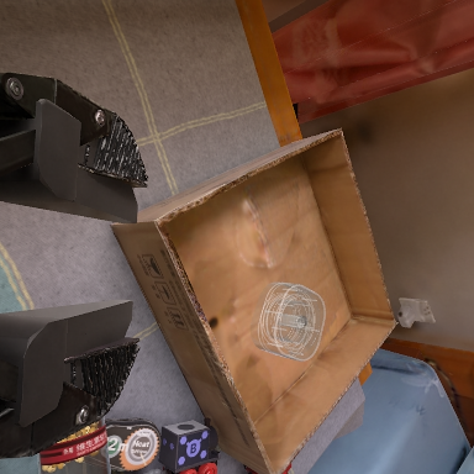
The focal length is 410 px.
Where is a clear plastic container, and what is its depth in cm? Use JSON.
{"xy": [291, 332], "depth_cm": 40.0}
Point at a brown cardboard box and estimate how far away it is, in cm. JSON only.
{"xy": [231, 251], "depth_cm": 39.6}
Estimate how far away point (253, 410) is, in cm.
41.3
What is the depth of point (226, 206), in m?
0.392
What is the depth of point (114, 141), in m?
0.155
